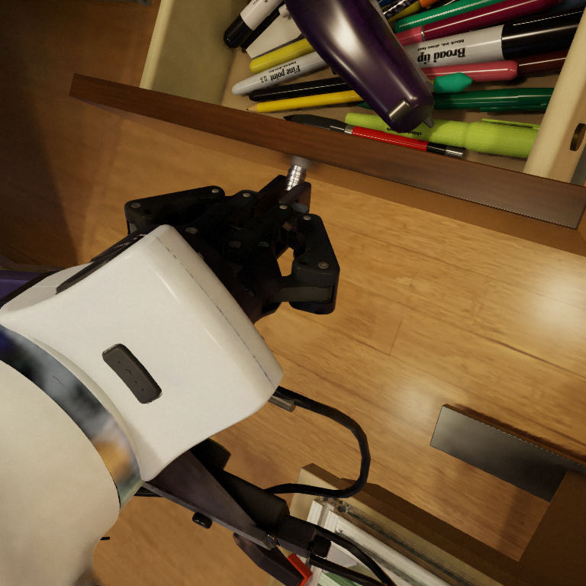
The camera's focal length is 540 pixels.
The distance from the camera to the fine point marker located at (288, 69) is 40.4 cm.
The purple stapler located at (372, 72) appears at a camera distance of 30.7 cm.
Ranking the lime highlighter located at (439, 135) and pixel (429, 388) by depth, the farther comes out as pixel (429, 388).
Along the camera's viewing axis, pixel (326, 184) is 151.7 cm out.
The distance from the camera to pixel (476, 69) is 32.1 cm.
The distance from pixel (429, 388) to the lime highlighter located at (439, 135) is 108.0 cm.
